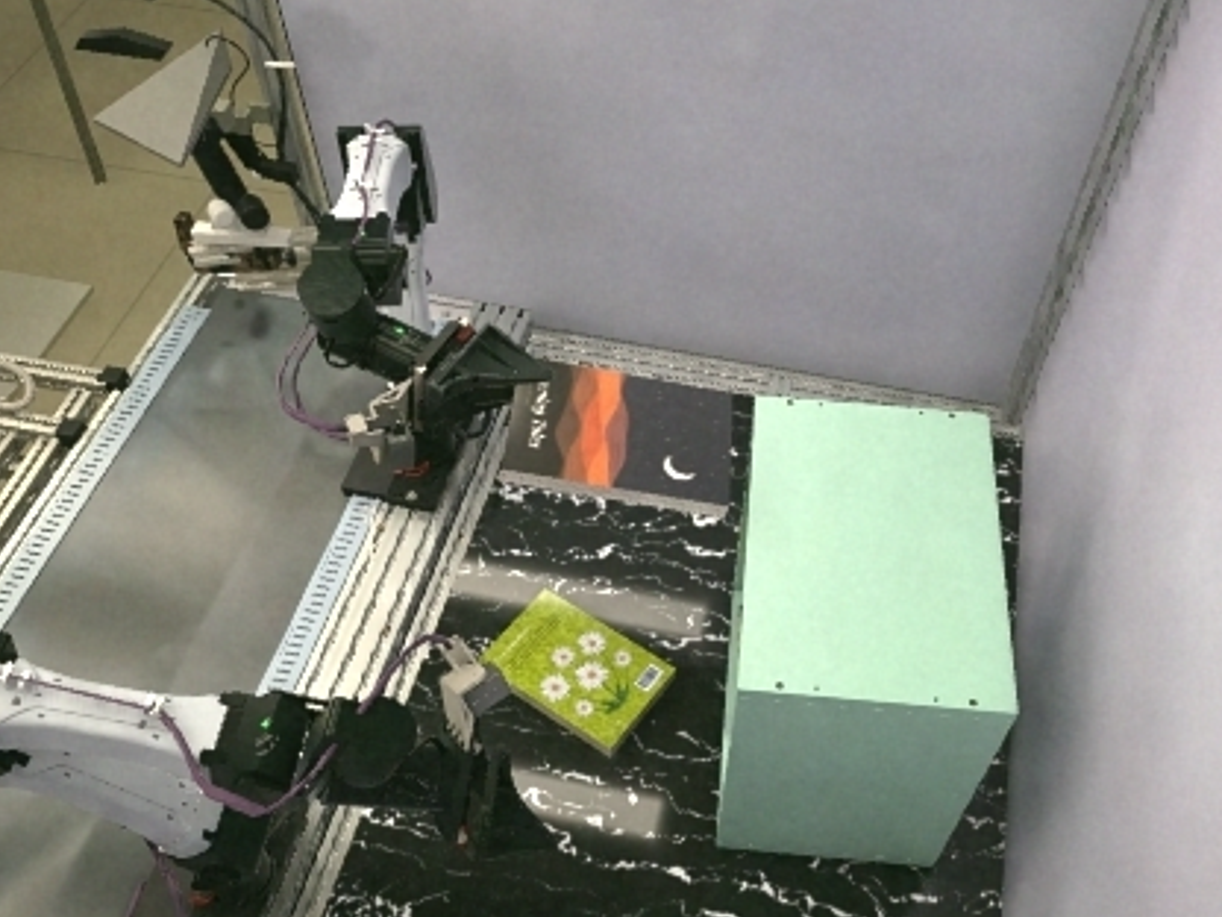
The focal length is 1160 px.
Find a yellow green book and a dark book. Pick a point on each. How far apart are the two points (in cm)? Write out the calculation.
Yellow green book: pixel (565, 668), depth: about 138.1 cm
Dark book: pixel (659, 427), depth: about 110.3 cm
Difference in the image plane: about 28.0 cm
Depth difference = 138.1 - 110.3 = 27.8 cm
Total distance = sqrt(difference in the image plane^2 + depth difference^2) = sqrt(28.0^2 + 27.8^2) = 39.5 cm
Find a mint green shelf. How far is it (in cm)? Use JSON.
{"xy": [906, 536], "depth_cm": 109.2}
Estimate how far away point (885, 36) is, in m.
1.313
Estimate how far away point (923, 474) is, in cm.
113.7
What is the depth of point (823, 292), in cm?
162.3
